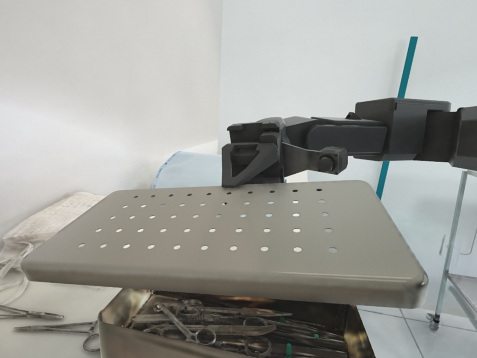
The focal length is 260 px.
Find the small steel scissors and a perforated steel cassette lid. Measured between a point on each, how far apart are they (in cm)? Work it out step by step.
Small steel scissors: at (166, 311), depth ~ 33.0 cm
Perforated steel cassette lid: at (362, 263), depth ~ 14.0 cm
Gap across the image ~ 19.3 cm
Depth gap = 33.0 - 14.0 = 19.0 cm
Total distance = sqrt(gap across the image**2 + depth gap**2) = sqrt(19.3**2 + 19.0**2) = 27.1 cm
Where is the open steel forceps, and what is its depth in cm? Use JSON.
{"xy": [23, 313], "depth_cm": 33.2}
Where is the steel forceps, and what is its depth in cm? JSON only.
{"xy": [90, 331], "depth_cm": 31.2}
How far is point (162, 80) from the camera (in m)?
0.92
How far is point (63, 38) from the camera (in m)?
0.54
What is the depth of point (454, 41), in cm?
119.0
